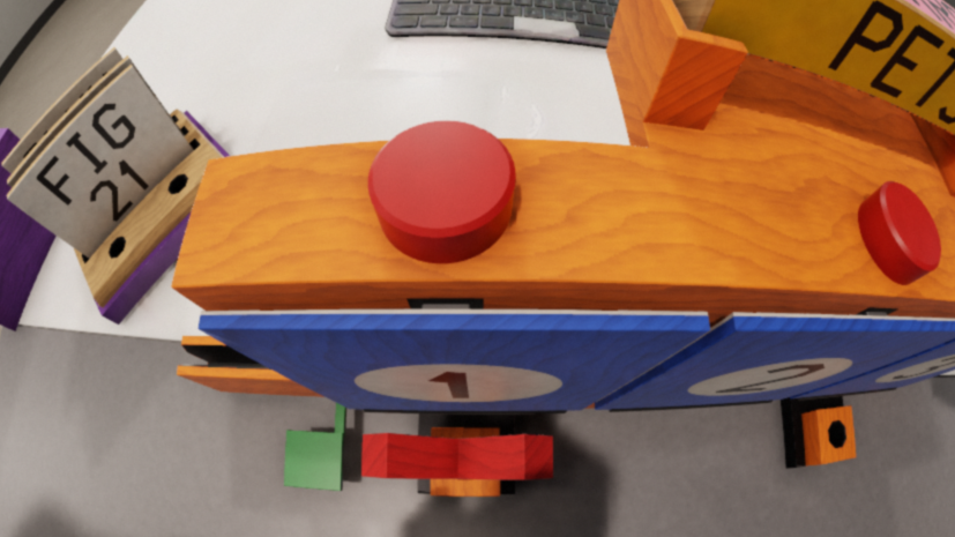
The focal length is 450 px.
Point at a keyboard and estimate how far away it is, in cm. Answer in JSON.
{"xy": [537, 15], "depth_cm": 32.4}
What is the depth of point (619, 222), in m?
0.08
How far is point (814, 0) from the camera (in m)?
0.05
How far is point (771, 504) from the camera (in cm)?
21.8
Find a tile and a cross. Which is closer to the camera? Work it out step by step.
Tile: pixel (119, 148), depth ≈ 20.2 cm
Cross: pixel (490, 456), depth ≈ 12.2 cm
Compare the depths: 12.2 < 20.2
Closer: cross
